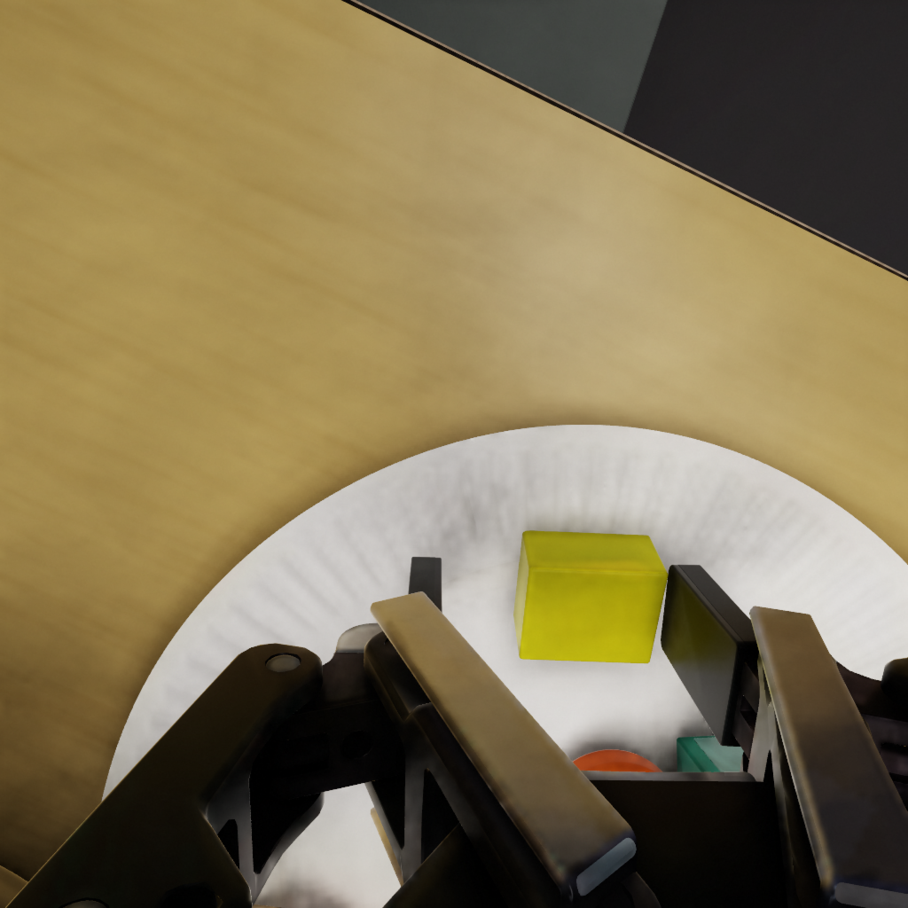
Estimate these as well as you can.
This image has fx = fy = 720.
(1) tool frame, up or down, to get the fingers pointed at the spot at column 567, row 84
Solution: up
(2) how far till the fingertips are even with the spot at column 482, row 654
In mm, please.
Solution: 13mm
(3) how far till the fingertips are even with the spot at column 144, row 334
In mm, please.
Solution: 32mm
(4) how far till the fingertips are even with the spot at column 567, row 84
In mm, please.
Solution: 164mm
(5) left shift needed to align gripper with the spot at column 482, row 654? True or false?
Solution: true
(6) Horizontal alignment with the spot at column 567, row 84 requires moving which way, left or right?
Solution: right
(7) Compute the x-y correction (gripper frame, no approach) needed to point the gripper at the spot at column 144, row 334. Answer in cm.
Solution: 10.1cm to the left, then 5.8cm up
